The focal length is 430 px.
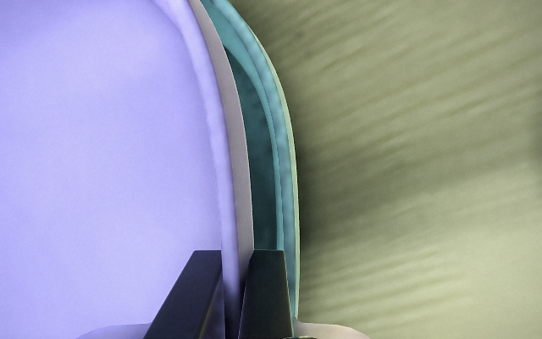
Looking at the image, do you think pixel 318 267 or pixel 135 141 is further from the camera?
pixel 318 267

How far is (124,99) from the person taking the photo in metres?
0.109

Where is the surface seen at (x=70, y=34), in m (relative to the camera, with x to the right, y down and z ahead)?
(-0.052, -0.035, 0.113)

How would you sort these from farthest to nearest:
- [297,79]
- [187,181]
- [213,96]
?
[297,79] → [187,181] → [213,96]

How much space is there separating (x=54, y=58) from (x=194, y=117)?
44 millimetres

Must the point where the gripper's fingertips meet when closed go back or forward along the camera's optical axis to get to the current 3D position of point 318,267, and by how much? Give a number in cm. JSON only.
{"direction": "forward", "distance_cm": 5.2}

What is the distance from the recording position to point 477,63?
4.69 inches

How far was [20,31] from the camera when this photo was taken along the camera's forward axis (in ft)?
0.388

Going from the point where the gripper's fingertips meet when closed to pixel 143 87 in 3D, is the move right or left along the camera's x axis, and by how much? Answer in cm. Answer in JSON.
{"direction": "left", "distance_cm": 2.5}

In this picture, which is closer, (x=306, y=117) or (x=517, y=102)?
(x=517, y=102)

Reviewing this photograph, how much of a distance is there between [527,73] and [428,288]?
2.63 inches

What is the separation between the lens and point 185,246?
0.358 ft

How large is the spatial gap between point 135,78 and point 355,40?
0.212 feet

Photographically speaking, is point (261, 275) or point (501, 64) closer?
point (261, 275)

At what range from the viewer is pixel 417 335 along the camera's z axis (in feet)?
0.441

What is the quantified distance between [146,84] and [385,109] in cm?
6.9

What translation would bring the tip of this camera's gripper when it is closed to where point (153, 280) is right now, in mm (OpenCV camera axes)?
(-24, 2, 23)

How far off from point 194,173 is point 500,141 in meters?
0.084

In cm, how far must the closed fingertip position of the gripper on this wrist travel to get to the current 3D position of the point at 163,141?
4.3

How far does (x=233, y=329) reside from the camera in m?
0.075

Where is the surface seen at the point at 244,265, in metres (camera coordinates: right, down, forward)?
(-0.005, 0.017, 0.077)

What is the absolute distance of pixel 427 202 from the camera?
128mm

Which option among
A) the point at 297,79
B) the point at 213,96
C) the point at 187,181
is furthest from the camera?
the point at 297,79

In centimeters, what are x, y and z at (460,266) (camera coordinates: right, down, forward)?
(5.6, 2.9, 12.8)

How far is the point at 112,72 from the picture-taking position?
110 mm

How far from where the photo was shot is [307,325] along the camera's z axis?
64mm

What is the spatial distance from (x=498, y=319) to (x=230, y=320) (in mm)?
91
